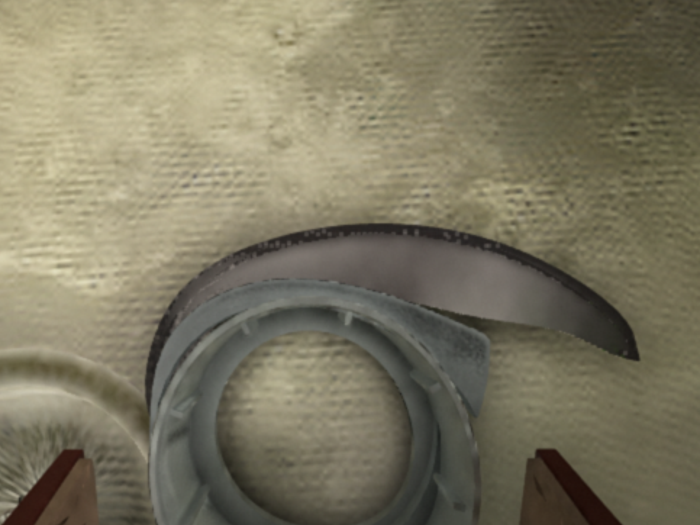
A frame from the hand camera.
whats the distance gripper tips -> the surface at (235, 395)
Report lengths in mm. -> The surface at (235, 395) sits 36 mm from the gripper's fingertips.
